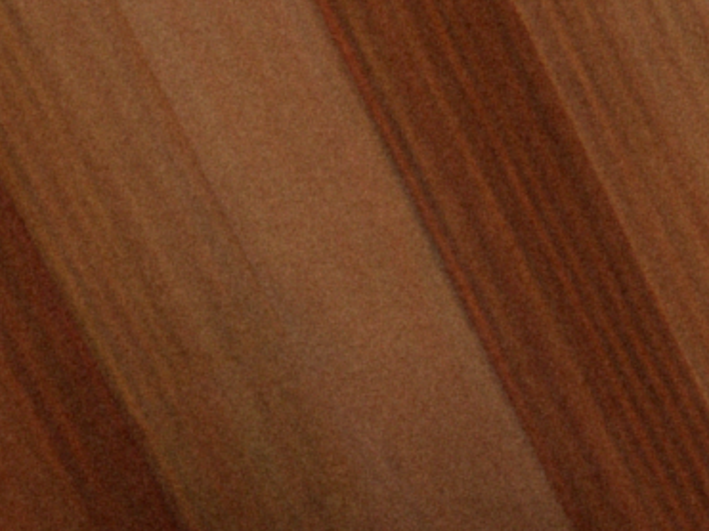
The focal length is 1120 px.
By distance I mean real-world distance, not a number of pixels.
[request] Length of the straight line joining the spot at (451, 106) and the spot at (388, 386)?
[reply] Approximately 2.0in.
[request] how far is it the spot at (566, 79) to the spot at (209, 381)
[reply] Approximately 3.2in.
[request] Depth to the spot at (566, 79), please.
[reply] Approximately 7.6in.
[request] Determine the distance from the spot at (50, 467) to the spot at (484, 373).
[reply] Approximately 3.0in.
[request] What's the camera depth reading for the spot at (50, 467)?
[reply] Approximately 7.7in.
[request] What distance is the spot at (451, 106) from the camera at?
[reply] Approximately 7.7in.
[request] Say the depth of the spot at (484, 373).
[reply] Approximately 7.7in.
